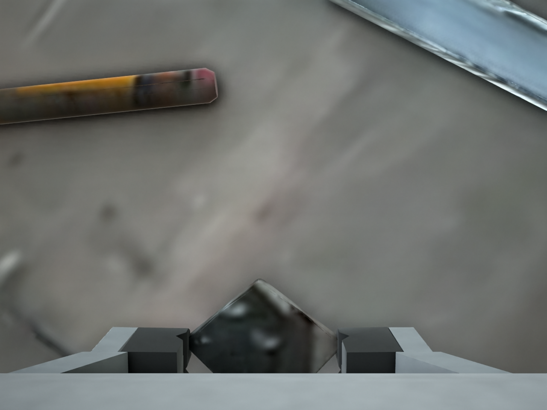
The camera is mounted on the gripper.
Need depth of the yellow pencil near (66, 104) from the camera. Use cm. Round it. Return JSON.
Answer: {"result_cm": 15}
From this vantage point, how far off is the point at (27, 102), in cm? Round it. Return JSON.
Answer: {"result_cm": 14}
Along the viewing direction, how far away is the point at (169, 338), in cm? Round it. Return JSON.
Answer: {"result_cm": 11}
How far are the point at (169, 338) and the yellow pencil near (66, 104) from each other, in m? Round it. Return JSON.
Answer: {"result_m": 0.07}
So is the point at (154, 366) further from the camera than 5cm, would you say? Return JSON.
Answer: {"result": true}
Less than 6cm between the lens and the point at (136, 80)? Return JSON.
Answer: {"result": false}
